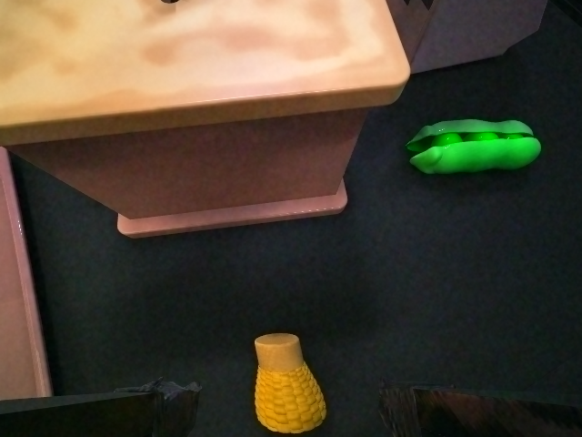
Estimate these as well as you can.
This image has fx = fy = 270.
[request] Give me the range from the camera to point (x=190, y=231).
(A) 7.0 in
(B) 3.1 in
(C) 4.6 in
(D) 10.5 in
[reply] (A) 7.0 in
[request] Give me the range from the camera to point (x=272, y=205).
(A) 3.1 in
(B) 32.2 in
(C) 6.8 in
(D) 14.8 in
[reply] (C) 6.8 in
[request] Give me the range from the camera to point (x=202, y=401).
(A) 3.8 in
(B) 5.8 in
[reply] (B) 5.8 in
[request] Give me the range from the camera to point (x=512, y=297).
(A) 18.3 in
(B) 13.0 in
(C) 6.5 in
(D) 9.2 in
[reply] (C) 6.5 in
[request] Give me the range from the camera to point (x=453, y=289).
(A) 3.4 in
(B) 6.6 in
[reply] (B) 6.6 in
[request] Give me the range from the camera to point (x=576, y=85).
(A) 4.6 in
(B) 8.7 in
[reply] (B) 8.7 in
